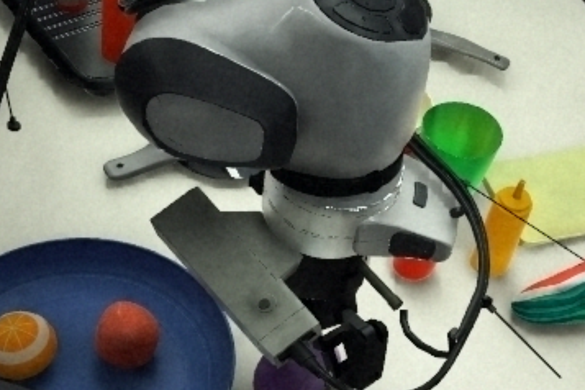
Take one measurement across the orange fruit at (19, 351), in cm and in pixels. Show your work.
Real span ≈ 5.5 cm
Edges: (19, 311), (19, 379)
Span in the image = 379 - 311 = 68 px
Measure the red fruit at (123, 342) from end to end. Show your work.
Real span ≈ 5.1 cm
Edges: (113, 363), (141, 306)
Span in the image = √((141 - 113)² + (363 - 306)²) = 64 px
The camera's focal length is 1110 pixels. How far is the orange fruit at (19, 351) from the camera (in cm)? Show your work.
Distance = focal length × real span / span in the image = 1110 × 5.5 / 68 = 89.8 cm
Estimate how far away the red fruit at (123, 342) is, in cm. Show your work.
Distance = focal length × real span / span in the image = 1110 × 5.1 / 64 = 88.5 cm
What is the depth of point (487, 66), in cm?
123.2
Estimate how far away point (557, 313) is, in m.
0.985
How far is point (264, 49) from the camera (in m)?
0.607
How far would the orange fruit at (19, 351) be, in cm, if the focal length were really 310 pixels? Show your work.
Distance = focal length × real span / span in the image = 310 × 5.5 / 68 = 25.1 cm
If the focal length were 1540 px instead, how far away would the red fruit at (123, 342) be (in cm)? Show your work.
Distance = focal length × real span / span in the image = 1540 × 5.1 / 64 = 122.7 cm
